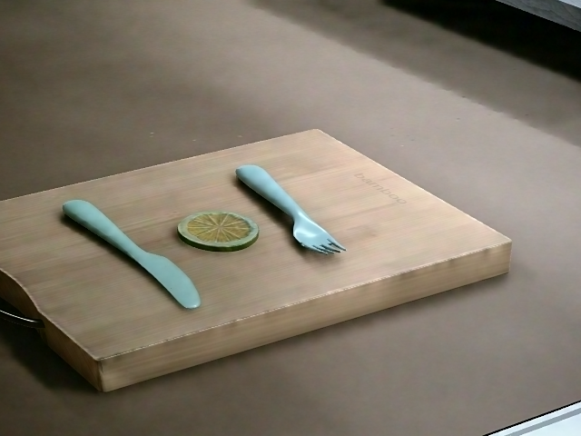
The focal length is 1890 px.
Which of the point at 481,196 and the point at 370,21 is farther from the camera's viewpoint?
the point at 370,21

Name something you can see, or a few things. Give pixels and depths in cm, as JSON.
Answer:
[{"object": "light blue fork", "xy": [261, 178], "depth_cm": 134.8}, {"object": "round greenish disc", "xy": [236, 229], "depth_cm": 128.3}, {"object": "light blue knife", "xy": [153, 262], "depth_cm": 123.4}]

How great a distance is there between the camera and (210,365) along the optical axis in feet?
3.842

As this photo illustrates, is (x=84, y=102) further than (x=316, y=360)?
Yes

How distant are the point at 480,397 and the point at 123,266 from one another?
0.254 metres

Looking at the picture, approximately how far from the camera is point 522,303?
125.9cm

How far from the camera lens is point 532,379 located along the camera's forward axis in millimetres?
1167

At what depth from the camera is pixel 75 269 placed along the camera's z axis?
4.039ft

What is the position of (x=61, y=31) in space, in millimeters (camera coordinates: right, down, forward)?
(-208, -170, 1723)

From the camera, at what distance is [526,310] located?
125.1 cm

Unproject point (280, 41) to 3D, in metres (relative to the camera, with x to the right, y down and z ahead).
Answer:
(-0.009, -0.160, 1.717)

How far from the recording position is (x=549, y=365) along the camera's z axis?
118.3cm

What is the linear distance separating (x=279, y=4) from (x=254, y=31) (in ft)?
0.266

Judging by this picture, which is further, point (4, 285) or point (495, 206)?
point (495, 206)

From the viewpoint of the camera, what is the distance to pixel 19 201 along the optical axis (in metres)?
1.325

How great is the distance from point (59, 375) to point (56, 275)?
0.296 feet

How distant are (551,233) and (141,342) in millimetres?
358

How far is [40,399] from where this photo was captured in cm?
112.8
